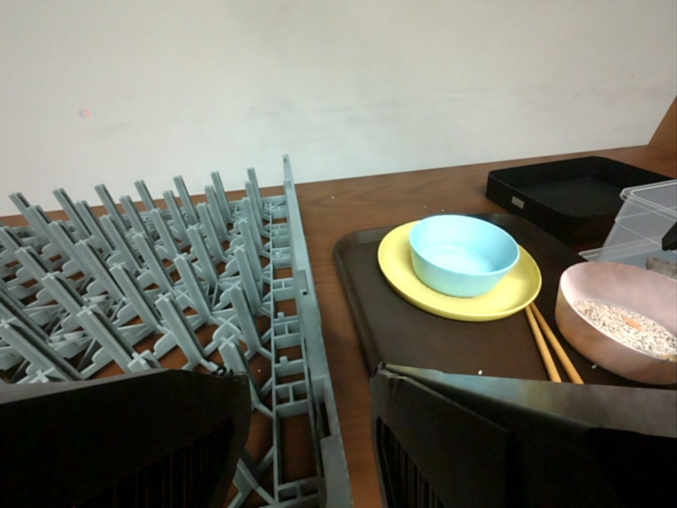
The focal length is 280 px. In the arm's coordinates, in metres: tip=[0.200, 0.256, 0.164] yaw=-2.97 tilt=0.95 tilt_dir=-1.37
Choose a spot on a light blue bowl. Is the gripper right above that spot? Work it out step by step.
Light blue bowl: at (472, 257)
Spot straight below the gripper: (331, 486)
Gap right in the image ≈ 0.175 m
Gap up in the image ≈ 0.262 m
Image right, in the arm's axes = (cos(yaw), sin(yaw)) = (cos(-2.97), sin(-2.97)) = (-0.985, -0.171)
Image up, in the arm's axes = (-sin(yaw), cos(yaw)) = (0.171, -0.985)
Move = gap right · image right + gap up · image up = 0.175 · (-0.985, -0.171) + 0.262 · (0.171, -0.985) = (-0.128, -0.288) m
Goal = tip + move = (0.200, 0.256) + (-0.128, -0.288) = (0.072, -0.032) m
Length of the move = √((-0.128)² + (-0.288)²) = 0.315 m
Lined up (within 0.02 m)? 0.315 ≥ 0.02, so no
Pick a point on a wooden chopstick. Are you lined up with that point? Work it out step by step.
Wooden chopstick: at (545, 356)
Spot straight below the gripper: (331, 486)
Gap right in the image ≈ 0.187 m
Gap up in the image ≈ 0.116 m
Image right, in the arm's axes = (cos(yaw), sin(yaw)) = (cos(-2.97), sin(-2.97)) = (-0.985, -0.171)
Image up, in the arm's axes = (-sin(yaw), cos(yaw)) = (0.171, -0.985)
Move = gap right · image right + gap up · image up = 0.187 · (-0.985, -0.171) + 0.116 · (0.171, -0.985) = (-0.164, -0.146) m
Goal = tip + move = (0.200, 0.256) + (-0.164, -0.146) = (0.036, 0.110) m
Length of the move = √((-0.164)² + (-0.146)²) = 0.220 m
Lined up (within 0.02 m)? 0.220 ≥ 0.02, so no
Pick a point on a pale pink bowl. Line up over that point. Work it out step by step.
Pale pink bowl: at (582, 279)
Spot straight below the gripper: (331, 486)
Gap right in the image ≈ 0.257 m
Gap up in the image ≈ 0.190 m
Image right, in the arm's axes = (cos(yaw), sin(yaw)) = (cos(-2.97), sin(-2.97)) = (-0.985, -0.171)
Image up, in the arm's axes = (-sin(yaw), cos(yaw)) = (0.171, -0.985)
Move = gap right · image right + gap up · image up = 0.257 · (-0.985, -0.171) + 0.190 · (0.171, -0.985) = (-0.221, -0.231) m
Goal = tip + move = (0.200, 0.256) + (-0.221, -0.231) = (-0.021, 0.025) m
Length of the move = √((-0.221)² + (-0.231)²) = 0.320 m
Already lined up (within 0.02 m)? 0.320 ≥ 0.02, so no
